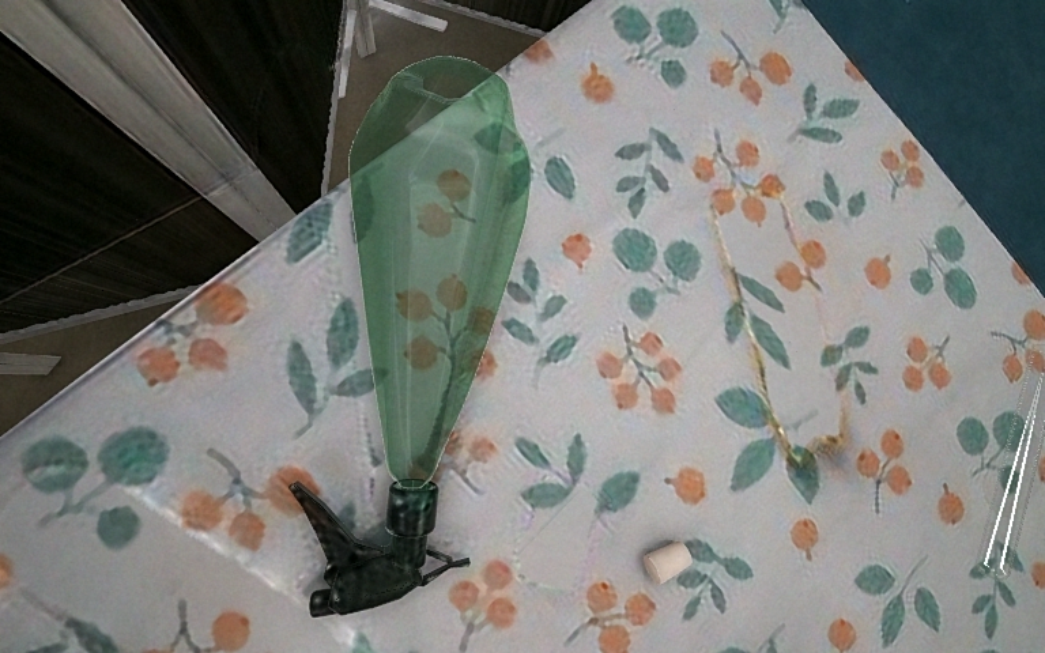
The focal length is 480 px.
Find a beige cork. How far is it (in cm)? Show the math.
Pixel: (678, 553)
Endpoints: (647, 572), (688, 552)
Apparent size = sqrt((688 - 647)**2 + (572 - 552)**2) = 46 px
Actual size ~ 3.0 cm
Depth = focal length * actual size / apparent size = 480 * 3.0 / 46 = 31.3 cm
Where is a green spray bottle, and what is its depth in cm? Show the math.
Pixel: (461, 196)
Endpoints: (428, 58), (463, 406)
Apparent size = sqrt((463 - 428)**2 + (406 - 58)**2) = 350 px
Actual size ~ 19.1 cm
Depth = focal length * actual size / apparent size = 480 * 19.1 / 350 = 26.2 cm
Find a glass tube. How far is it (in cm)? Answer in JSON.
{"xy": [1004, 550], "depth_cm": 36.6}
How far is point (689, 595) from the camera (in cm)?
33.6
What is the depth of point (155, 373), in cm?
28.8
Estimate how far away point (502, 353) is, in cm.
32.9
